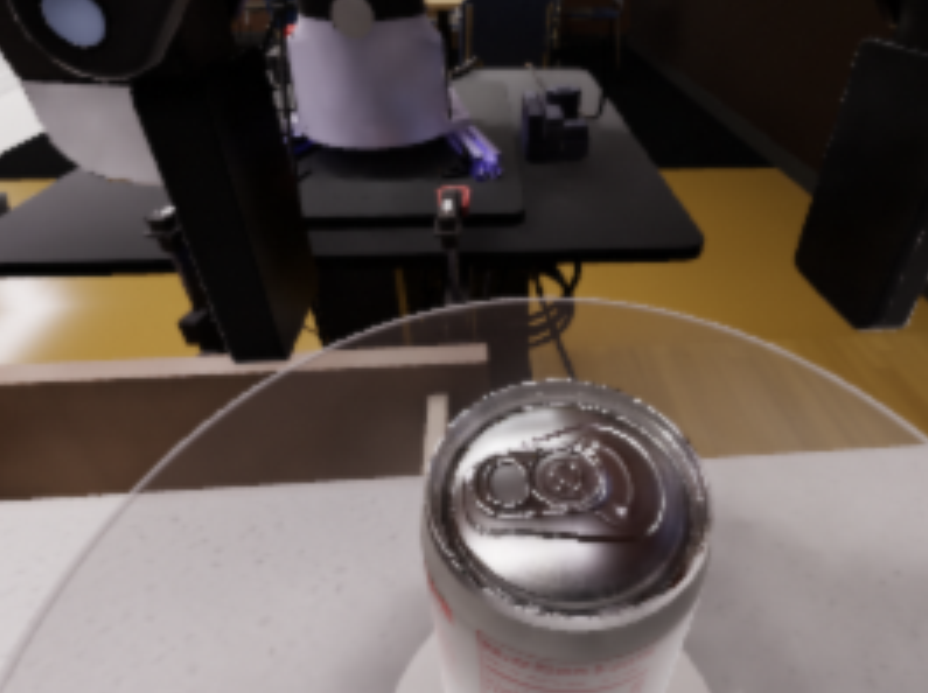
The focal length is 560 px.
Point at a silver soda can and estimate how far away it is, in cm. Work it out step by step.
Pixel: (548, 687)
Edges: (430, 600), (700, 600)
Span in pixels = 700 - 430 = 270 px
Physical span ≈ 4.7 cm
Distance = focal length * physical span / span in pixels = 560 * 4.7 / 270 = 9.7 cm
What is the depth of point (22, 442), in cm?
36.5
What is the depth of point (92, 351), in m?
1.620
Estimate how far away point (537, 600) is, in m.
0.091
